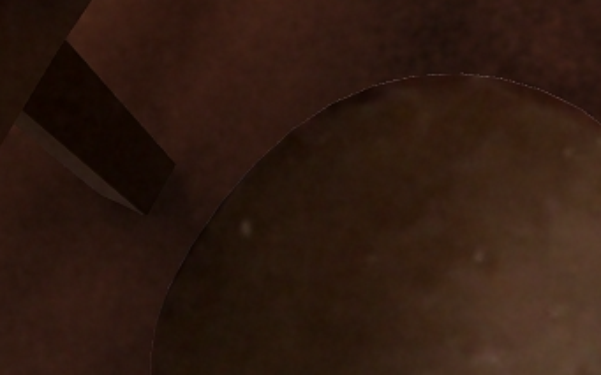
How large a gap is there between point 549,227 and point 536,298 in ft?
0.106

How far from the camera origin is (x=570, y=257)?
0.399 meters

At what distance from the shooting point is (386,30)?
1067mm

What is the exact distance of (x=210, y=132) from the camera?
3.504ft

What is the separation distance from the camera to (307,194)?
1.405 feet

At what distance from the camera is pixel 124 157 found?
942mm

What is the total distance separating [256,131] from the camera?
1058mm

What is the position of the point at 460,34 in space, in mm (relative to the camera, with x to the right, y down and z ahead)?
(186, -177, 1048)

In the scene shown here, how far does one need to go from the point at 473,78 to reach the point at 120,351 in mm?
666

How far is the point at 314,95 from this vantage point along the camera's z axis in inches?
41.68

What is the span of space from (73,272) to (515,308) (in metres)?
0.733

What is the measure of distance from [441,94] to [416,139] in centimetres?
2.6

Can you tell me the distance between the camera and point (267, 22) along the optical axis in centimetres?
109.9

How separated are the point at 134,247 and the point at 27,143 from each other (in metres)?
0.196

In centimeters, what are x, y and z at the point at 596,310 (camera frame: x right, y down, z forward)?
(12.6, 5.3, 39.0)

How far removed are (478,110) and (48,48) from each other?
20.5 cm

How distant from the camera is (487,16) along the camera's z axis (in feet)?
3.438

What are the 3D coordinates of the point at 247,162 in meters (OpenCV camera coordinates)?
(-0.060, -0.028, 1.048)
